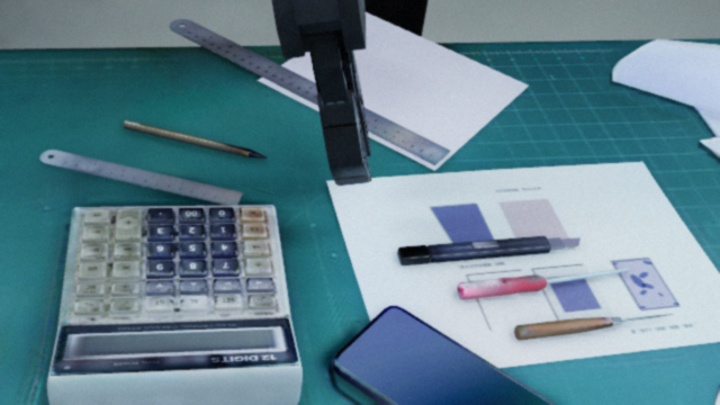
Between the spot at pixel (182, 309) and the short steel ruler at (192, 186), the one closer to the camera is the spot at pixel (182, 309).
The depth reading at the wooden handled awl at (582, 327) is 0.711 m.
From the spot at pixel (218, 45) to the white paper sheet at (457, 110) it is 0.246 m.
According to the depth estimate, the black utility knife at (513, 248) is 0.769 m from the camera.
